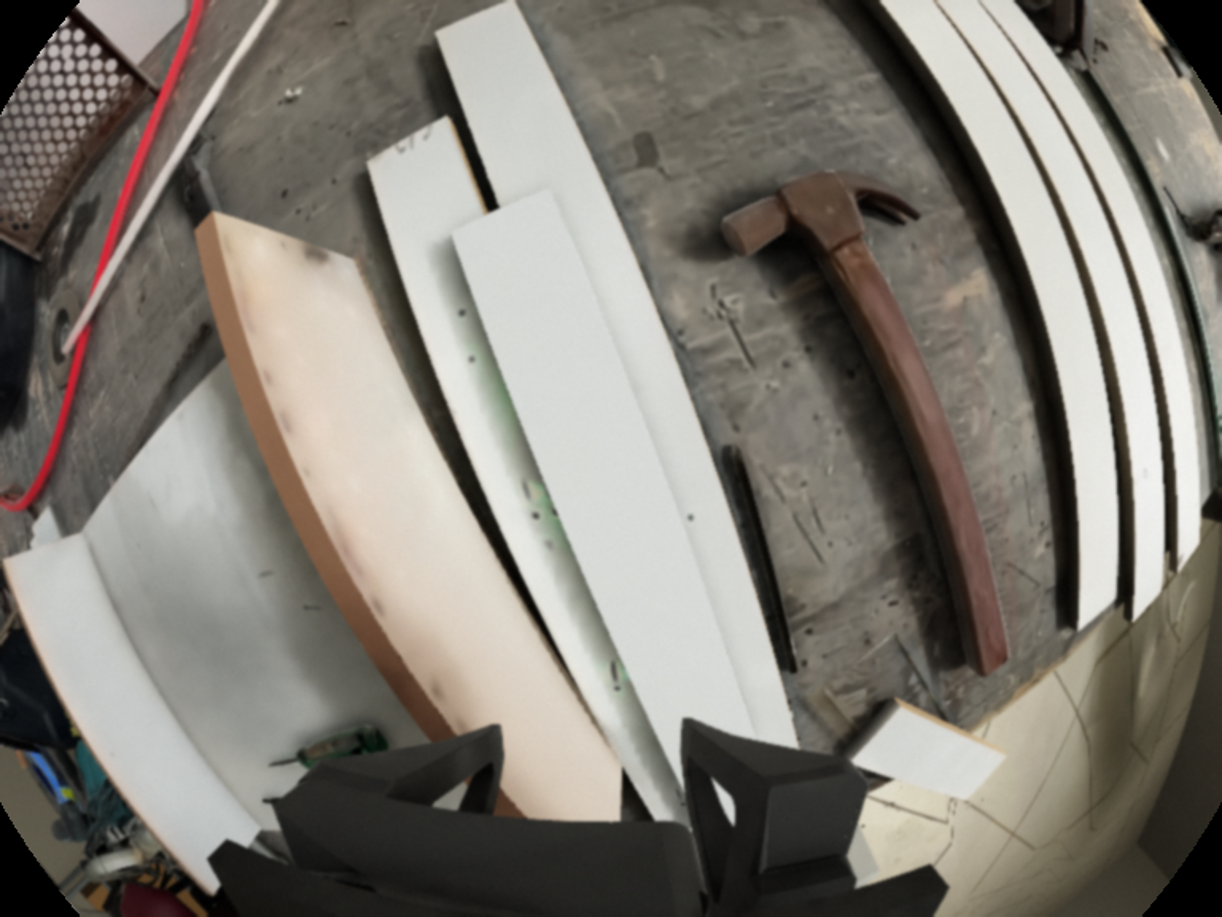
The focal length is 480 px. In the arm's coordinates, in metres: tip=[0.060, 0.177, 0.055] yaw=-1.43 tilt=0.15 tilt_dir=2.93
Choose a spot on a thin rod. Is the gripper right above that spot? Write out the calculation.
Thin rod: at (206, 327)
Going straight down, the gripper lands at: (611, 587)
Offset right in the image ≈ -0.331 m
Offset up in the image ≈ 0.175 m
Image right, in the arm's axes = (cos(yaw), sin(yaw)) = (cos(-1.43), sin(-1.43)) = (0.140, -0.990)
Image up, in the arm's axes = (-sin(yaw), cos(yaw)) = (0.990, 0.140)
Move = offset right · image right + offset up · image up = -0.331 · (0.140, -0.990) + 0.175 · (0.990, 0.140) = (0.127, 0.352) m
Target = tip + move = (0.060, 0.177) + (0.127, 0.352) = (0.187, 0.529) m
Distance to move = √(0.127² + 0.352²) = 0.374 m
Lined up (within 0.02 m)? 0.374 ≥ 0.02, so no
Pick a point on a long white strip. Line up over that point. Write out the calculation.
Long white strip: at (1073, 373)
Going straight down, the gripper lands at: (611, 587)
Offset right in the image ≈ 0.341 m
Offset up in the image ≈ 0.137 m
Image right, in the arm's axes = (cos(yaw), sin(yaw)) = (cos(-1.43), sin(-1.43)) = (0.140, -0.990)
Image up, in the arm's axes = (-sin(yaw), cos(yaw)) = (0.990, 0.140)
Move = offset right · image right + offset up · image up = 0.341 · (0.140, -0.990) + 0.137 · (0.990, 0.140) = (0.183, -0.318) m
Target = tip + move = (0.060, 0.177) + (0.183, -0.318) = (0.243, -0.141) m
Distance to move = √(0.183² + (-0.318)²) = 0.367 m
Already lined up (within 0.02 m)? 0.367 ≥ 0.02, so no
